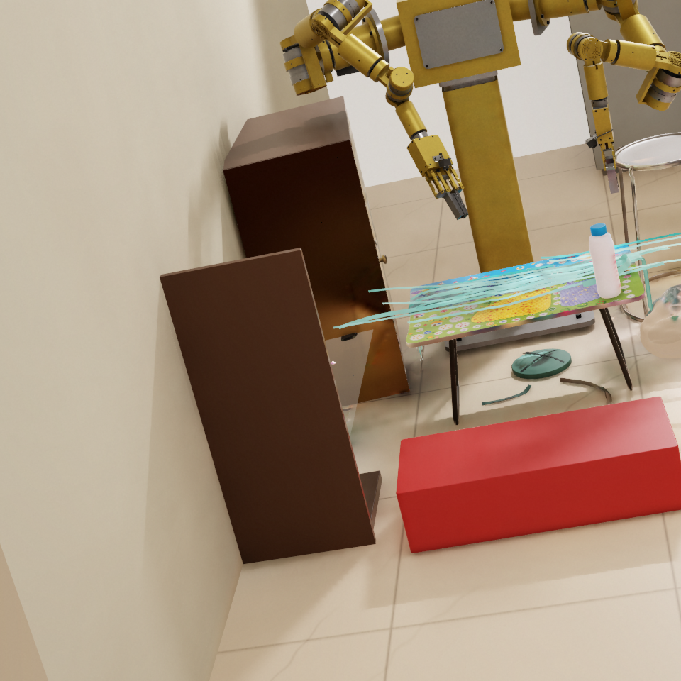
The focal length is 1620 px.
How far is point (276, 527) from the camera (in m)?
3.882
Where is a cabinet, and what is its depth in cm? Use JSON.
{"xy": [380, 261], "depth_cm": 454.4}
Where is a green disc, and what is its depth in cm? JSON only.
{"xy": [553, 360], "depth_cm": 454.0}
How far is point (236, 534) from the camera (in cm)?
390.3
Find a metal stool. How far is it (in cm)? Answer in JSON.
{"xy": [675, 147], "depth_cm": 460.9}
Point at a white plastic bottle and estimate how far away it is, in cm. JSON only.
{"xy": [607, 267], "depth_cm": 408.3}
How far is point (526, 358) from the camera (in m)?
4.601
